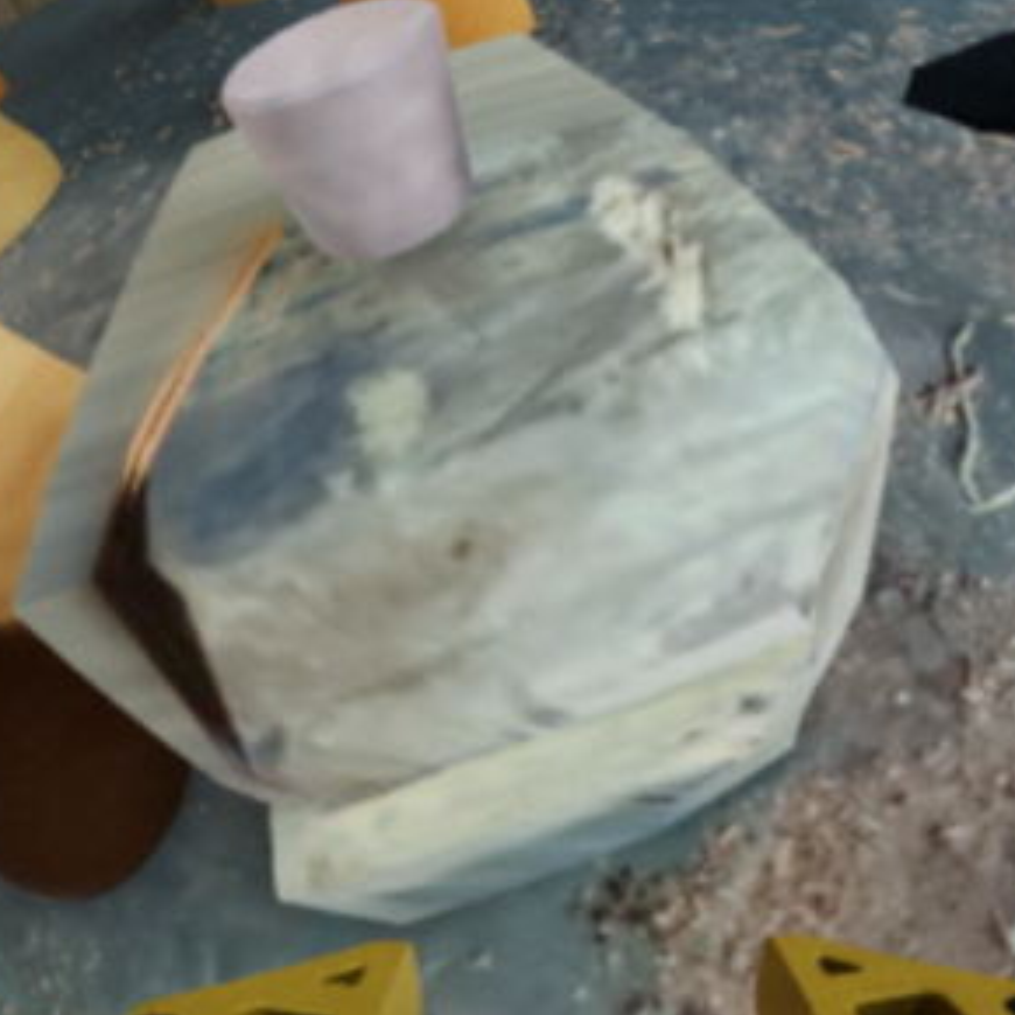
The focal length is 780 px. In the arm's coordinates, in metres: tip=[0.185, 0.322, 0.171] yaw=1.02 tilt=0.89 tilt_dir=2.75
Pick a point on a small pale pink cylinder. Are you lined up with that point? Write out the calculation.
Small pale pink cylinder: pixel (397, 166)
Spot straight below the gripper: (678, 957)
Error right in the image: about -0.041 m
Error up in the image: about 0.164 m
Image right, in the arm's axes = (cos(yaw), sin(yaw)) = (cos(1.02), sin(1.02)) = (0.523, 0.852)
Image up, in the arm's axes = (-sin(yaw), cos(yaw)) = (-0.852, 0.523)
Move = error right * image right + error up * image up = -0.041 * (0.523, 0.852) + 0.164 * (-0.852, 0.523) = (-0.161, 0.051) m
Target = tip + move = (0.185, 0.322) + (-0.161, 0.051) = (0.024, 0.373) m
Length of the move = sqrt((-0.161)^2 + 0.051^2) = 0.169 m
Lined up (within 0.02 m)? 0.169 >= 0.02, so no
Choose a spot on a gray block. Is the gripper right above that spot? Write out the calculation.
Gray block: pixel (439, 484)
Spot straight below the gripper: (678, 957)
Error right in the image: about -0.032 m
Error up in the image: about 0.090 m
Image right, in the arm's axes = (cos(yaw), sin(yaw)) = (cos(1.02), sin(1.02)) = (0.523, 0.852)
Image up, in the arm's axes = (-sin(yaw), cos(yaw)) = (-0.852, 0.523)
Move = error right * image right + error up * image up = -0.032 * (0.523, 0.852) + 0.090 * (-0.852, 0.523) = (-0.093, 0.020) m
Target = tip + move = (0.185, 0.322) + (-0.093, 0.020) = (0.092, 0.342) m
Length of the move = sqrt((-0.093)^2 + 0.020^2) = 0.095 m
Lined up (within 0.02 m)? 0.095 >= 0.02, so no
